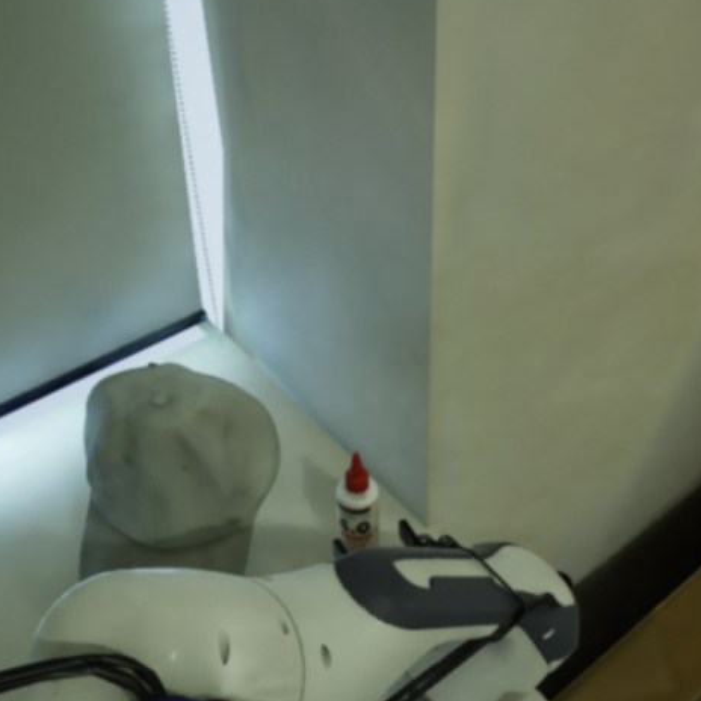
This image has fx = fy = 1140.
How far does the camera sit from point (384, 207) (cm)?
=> approximately 100.9cm
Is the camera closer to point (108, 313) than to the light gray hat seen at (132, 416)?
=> nope
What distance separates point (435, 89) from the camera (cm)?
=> approximately 87.2cm
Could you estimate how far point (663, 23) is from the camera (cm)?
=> approximately 100.9cm
